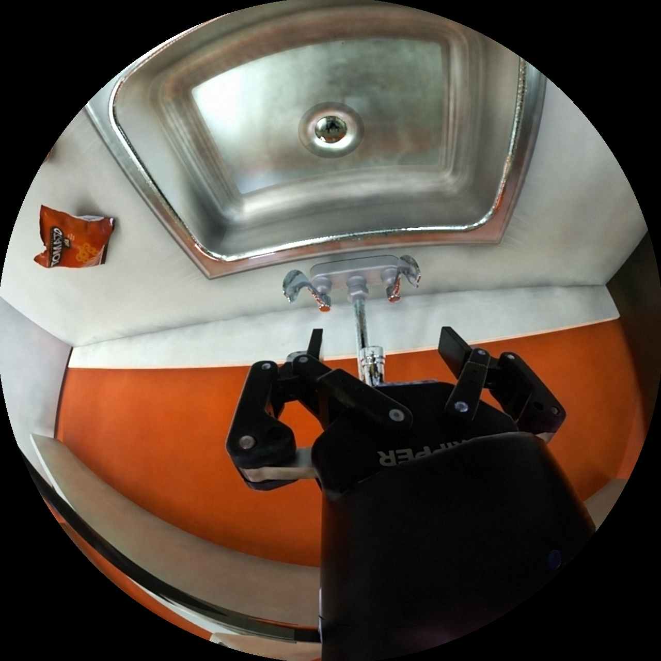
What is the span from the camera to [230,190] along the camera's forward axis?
30.3 centimetres

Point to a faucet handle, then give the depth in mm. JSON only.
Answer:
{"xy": [292, 279], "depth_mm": 233}

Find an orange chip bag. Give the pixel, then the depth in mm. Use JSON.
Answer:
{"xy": [95, 233], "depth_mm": 180}

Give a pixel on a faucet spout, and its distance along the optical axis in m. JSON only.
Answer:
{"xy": [368, 374], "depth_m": 0.174}

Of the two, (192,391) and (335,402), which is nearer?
(335,402)

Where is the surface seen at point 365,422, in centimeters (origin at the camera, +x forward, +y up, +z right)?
(7.7, -3.3, 1.2)

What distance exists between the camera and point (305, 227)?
30.6 centimetres

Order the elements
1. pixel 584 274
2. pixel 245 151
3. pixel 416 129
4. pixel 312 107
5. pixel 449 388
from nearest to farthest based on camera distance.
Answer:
1. pixel 449 388
2. pixel 312 107
3. pixel 416 129
4. pixel 245 151
5. pixel 584 274

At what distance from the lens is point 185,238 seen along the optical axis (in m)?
0.260

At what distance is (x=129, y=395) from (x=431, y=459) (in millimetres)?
713

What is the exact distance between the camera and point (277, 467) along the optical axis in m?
0.066

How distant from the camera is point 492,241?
0.882 feet

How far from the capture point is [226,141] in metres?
0.227

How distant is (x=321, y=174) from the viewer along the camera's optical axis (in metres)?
0.298

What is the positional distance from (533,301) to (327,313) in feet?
1.431

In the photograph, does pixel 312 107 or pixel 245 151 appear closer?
pixel 312 107

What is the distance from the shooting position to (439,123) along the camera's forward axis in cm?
20.4

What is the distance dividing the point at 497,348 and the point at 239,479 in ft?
1.685

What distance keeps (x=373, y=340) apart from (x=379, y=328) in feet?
0.081

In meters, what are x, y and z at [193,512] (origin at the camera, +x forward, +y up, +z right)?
(0.291, -0.354, -0.266)
